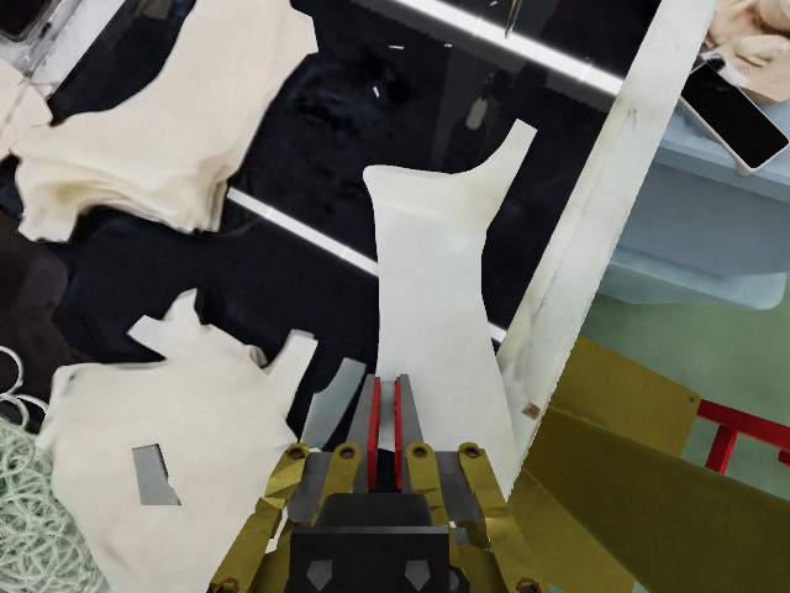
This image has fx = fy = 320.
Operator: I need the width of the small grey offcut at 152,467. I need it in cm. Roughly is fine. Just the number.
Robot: 2
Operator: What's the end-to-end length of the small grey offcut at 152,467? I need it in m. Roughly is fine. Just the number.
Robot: 0.04
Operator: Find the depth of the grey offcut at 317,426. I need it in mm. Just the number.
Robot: 218
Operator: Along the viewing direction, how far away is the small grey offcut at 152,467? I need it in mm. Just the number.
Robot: 198
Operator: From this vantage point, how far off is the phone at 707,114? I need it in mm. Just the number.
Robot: 391
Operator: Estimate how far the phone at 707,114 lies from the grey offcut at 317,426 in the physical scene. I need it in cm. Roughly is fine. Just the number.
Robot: 57
